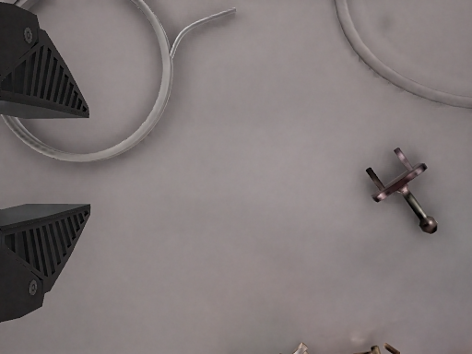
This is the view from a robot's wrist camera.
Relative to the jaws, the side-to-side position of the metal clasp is 16 cm right.
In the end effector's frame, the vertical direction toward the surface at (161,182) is down.
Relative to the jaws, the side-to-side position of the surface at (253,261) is 8 cm right.
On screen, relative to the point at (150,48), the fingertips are lower.
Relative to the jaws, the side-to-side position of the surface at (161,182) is 3 cm right.
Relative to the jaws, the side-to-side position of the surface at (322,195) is 11 cm right.
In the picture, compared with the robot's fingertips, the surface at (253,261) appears lower.
